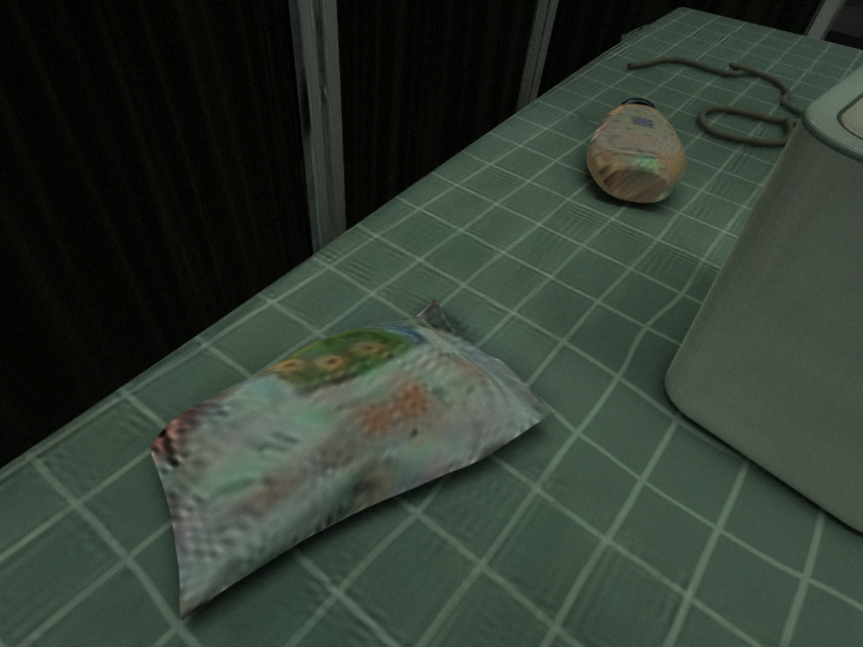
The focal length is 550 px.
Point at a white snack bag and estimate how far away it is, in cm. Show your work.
Position in the image: (433, 422)
Edge pixels: (172, 522), (485, 353)
Size in pixels = √((485 - 172)² + (522 - 353)²) = 356 px
Physical size ≈ 17.1 cm
Distance = focal length × physical size / size in pixels = 550 × 17.1 / 356 = 26.4 cm
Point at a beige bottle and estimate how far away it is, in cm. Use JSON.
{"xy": [649, 147], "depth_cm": 44.5}
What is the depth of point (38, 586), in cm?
23.0
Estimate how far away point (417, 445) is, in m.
0.252
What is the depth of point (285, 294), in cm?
36.0
